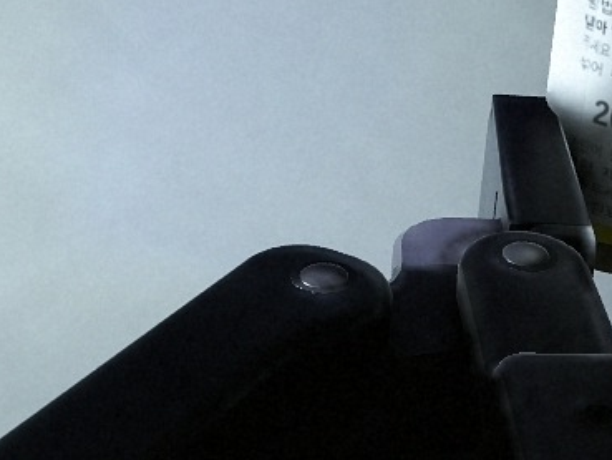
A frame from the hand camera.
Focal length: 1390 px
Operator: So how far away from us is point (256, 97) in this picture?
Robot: 11.2 in
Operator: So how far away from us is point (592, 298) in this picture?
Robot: 4.7 in
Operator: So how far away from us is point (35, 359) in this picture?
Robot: 13.3 in
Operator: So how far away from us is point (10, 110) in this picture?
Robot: 11.4 in
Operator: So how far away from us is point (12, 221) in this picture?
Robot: 12.2 in
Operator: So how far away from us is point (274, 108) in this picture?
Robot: 11.3 in
